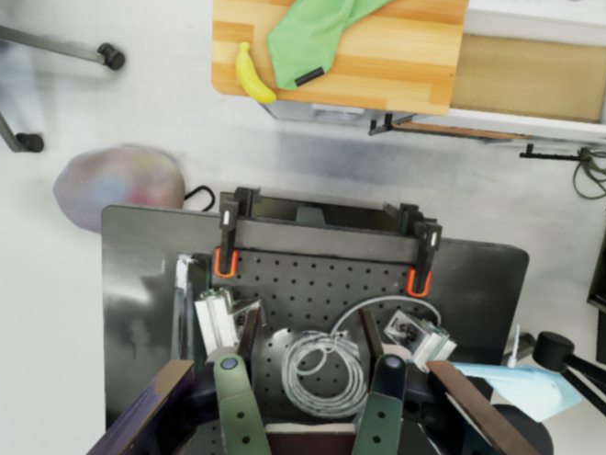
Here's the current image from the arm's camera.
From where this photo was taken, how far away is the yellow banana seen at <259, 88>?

516 mm

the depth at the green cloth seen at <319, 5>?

495 mm

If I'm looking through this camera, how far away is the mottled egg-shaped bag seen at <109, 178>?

1002 mm

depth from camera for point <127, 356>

506 mm

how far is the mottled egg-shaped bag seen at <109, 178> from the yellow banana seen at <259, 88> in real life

708 mm

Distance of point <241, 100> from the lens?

1089 mm

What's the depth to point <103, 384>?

1335 mm

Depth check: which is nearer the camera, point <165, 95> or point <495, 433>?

point <495, 433>

